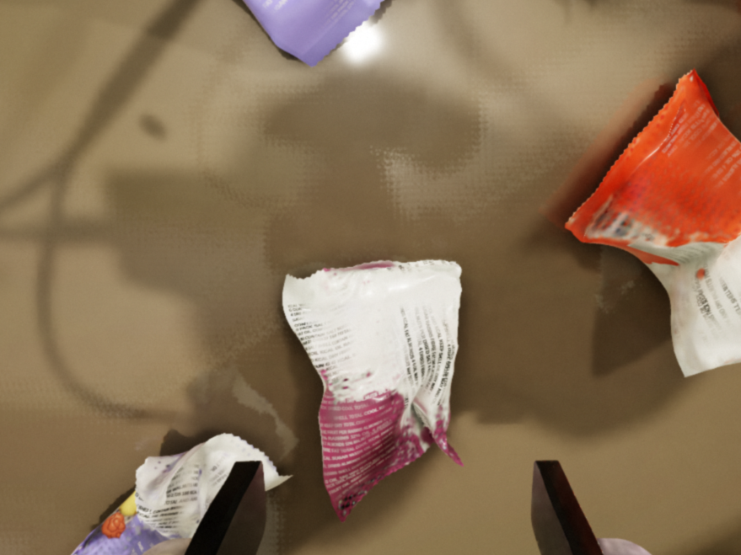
How much lateral travel brings the tool tip in line with the surface at (x=196, y=255)?
A) left by 3.3 inches
B) right by 3.3 inches
A
how far to strafe and how far to raise or lower to aim at the surface at (x=225, y=77)
A) right by 2.5 inches, then up by 4.8 inches
B) left by 2.5 inches, then up by 4.8 inches
C) right by 2.5 inches, then down by 4.8 inches
D) left by 2.5 inches, then down by 4.8 inches
B
Let me know the depth of the surface at (x=196, y=255).
A) 11.2 inches
B) 7.5 inches
C) 16.5 inches
B
What up/down adjustment of the end effector, in its own frame, centers it on the surface at (x=196, y=255)?
A) up by 2.1 inches
B) down by 2.1 inches
A
How far should the end effector advance along its axis to be level with the surface at (x=225, y=77)?
A) 0.5 inches
B) 1.1 inches
C) 2.4 inches
C
